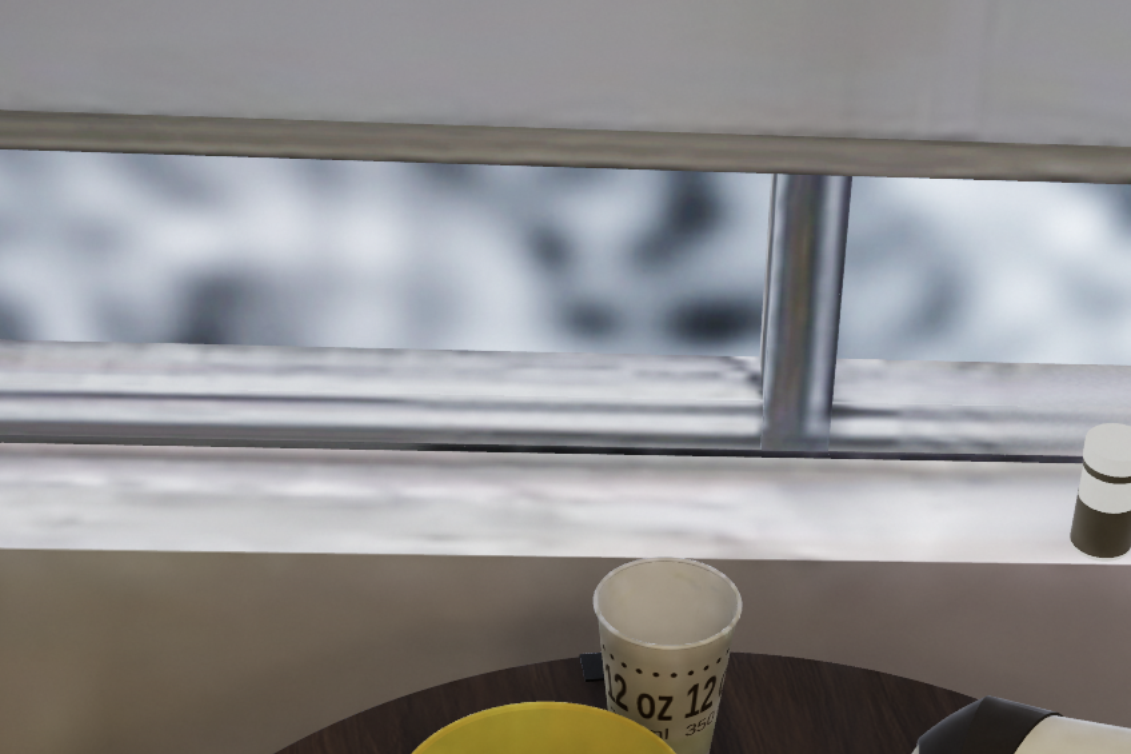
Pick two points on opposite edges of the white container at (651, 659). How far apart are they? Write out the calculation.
Actual size ≈ 7.8 cm
Opposite edges: (601, 648), (725, 676)
Size in the image = sqrt((725 - 601)^2 + (676 - 648)^2) = 127 px
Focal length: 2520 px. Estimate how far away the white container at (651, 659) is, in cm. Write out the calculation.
Distance = focal length * actual size / size in the image = 2520 * 7.8 / 127 = 154.8 cm
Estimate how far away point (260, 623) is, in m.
2.097
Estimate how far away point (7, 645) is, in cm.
209.1
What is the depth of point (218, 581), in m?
2.066
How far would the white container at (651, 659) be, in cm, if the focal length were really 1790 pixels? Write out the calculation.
Distance = focal length * actual size / size in the image = 1790 * 7.8 / 127 = 109.9 cm
